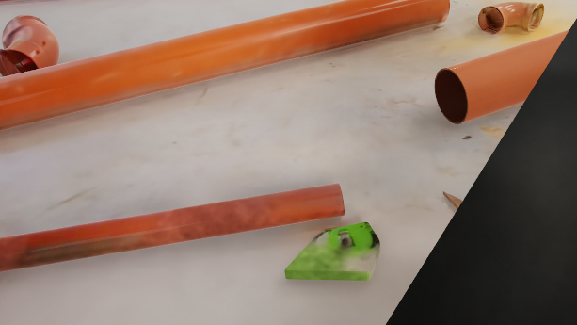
Prompt: Tell me how far into the scene the small pipe elbow at (523, 17) sits, measured from the camera. Report lengths in centimeters.
Response: 125.4

Prompt: How far away from the viewer does the thin reddish pipe at (14, 259) sit in centimeters?
Response: 81.2

Prompt: How much farther from the camera is the long orange pipe at (151, 61) than the spot at (504, 76) in centimeters?
Response: 18.5

Prompt: Which sits in front relative to the camera, the spot at (524, 257) or the green wedge at (329, 258)?
Response: spot at (524, 257)

